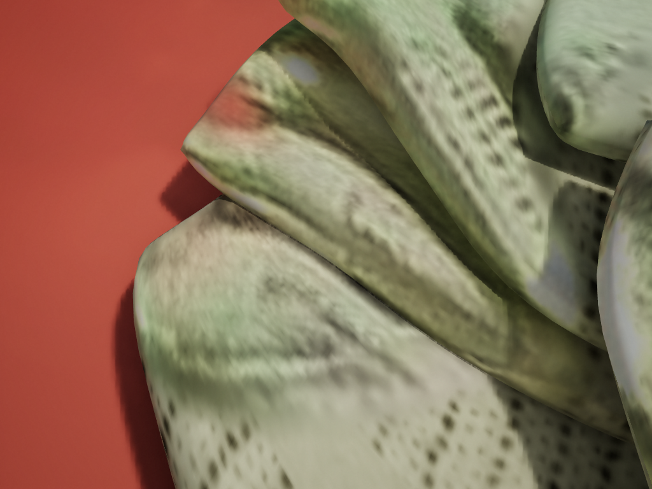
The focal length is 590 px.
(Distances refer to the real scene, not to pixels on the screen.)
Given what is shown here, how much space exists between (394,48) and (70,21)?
0.859ft

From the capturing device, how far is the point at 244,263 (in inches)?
8.56

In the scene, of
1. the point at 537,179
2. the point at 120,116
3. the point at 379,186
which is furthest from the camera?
the point at 120,116

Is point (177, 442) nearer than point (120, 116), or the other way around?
point (177, 442)

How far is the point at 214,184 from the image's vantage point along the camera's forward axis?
248 mm

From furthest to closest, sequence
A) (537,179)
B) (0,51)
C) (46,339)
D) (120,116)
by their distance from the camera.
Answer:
(0,51) → (120,116) → (46,339) → (537,179)

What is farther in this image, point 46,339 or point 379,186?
point 46,339

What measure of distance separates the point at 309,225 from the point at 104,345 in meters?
0.11

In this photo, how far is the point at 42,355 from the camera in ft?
0.81

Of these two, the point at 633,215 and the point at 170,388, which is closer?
the point at 633,215

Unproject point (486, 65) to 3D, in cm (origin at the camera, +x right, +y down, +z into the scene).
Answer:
(6.1, -6.8, 22.5)

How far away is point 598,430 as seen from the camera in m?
0.20

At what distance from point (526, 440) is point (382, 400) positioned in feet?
0.16

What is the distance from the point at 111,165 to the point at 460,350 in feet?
0.67

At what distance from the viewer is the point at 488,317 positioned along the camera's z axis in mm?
199

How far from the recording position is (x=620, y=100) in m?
0.18

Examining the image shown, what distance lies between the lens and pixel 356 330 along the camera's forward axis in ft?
0.68

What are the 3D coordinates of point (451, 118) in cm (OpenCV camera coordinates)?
(4.3, -4.3, 20.3)

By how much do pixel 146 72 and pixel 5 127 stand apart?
0.275 ft

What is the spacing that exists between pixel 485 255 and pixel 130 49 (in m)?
0.27

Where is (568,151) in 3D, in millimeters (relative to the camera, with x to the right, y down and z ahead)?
(88, -34, 213)

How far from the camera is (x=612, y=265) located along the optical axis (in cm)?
15.9

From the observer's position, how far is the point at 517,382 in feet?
0.66
